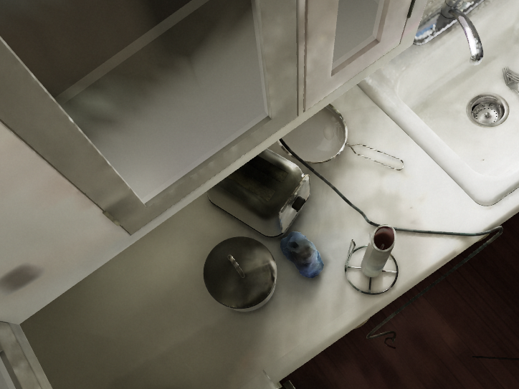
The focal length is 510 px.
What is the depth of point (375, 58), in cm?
87.1
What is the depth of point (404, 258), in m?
1.26
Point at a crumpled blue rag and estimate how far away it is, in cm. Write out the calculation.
Position in the image: (307, 251)
Opposite edges: (286, 236), (319, 272)
Apparent span = sqrt((319 - 286)^2 + (272 - 236)^2) = 49 px
True span ≈ 12.1 cm
Distance from the camera = focal length * true span / apparent span = 510 * 12.1 / 49 = 125.9 cm
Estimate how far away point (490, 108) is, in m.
1.55
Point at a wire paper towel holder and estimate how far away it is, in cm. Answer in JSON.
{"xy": [369, 289], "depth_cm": 125.1}
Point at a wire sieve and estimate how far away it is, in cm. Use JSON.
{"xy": [319, 149], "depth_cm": 137.8}
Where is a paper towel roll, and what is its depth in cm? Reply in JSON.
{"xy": [372, 263], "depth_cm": 111.5}
